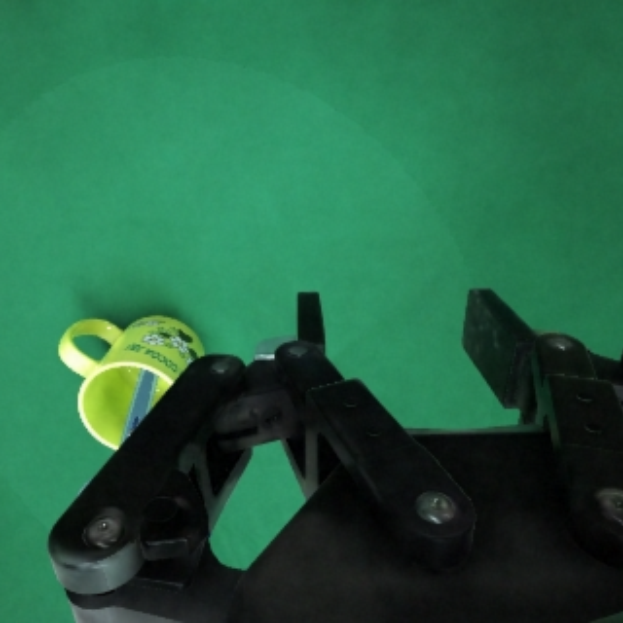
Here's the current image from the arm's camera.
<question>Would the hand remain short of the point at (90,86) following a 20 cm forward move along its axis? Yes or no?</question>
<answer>yes</answer>
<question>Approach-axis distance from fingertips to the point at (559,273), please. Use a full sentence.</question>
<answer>The along-axis distance from the fingertips to the point at (559,273) works out to 26.5 cm.</answer>
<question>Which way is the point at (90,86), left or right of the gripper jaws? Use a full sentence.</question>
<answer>The lateral correction needed for the point at (90,86) is to the left.</answer>
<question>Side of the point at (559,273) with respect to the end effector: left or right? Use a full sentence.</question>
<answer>Aligning the TCP with the point at (559,273) requires a shift to the right.</answer>
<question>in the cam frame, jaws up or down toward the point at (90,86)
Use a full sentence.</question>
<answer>From the wrist cam's viewpoint, getting the tool on the point at (90,86) means going up.</answer>
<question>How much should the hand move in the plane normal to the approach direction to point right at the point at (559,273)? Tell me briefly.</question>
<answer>Go 20.8 cm to the right and 8.6 cm down.</answer>
